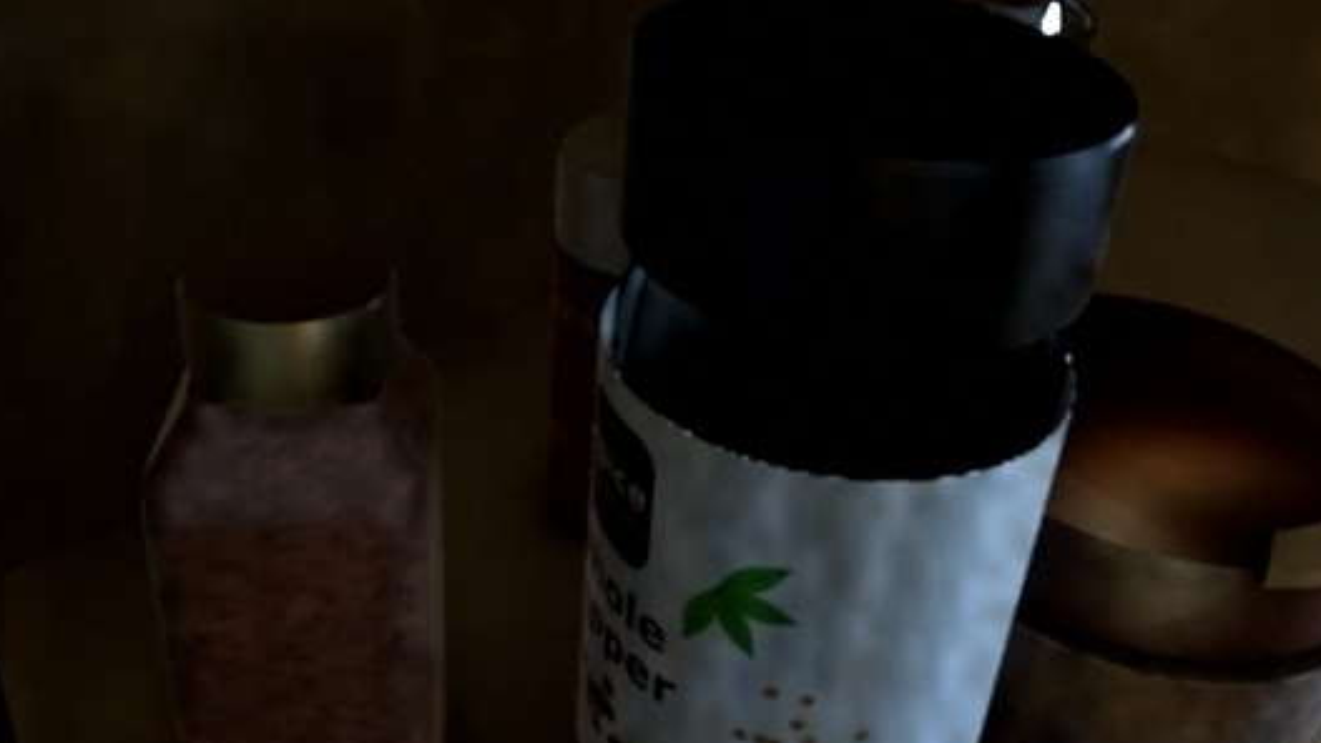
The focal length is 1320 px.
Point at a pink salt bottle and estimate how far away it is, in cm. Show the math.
Location: (337, 638)
Opposite edges: (155, 605), (444, 600)
Size in the image = √((444 − 155)² + (605 − 600)²) = 289 px
Real size ≈ 4.7 cm
Depth = focal length × real size / size in the image = 1320 × 4.7 / 289 = 21.5 cm
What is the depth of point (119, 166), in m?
0.288
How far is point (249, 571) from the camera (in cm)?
20.5
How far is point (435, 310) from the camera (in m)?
0.397
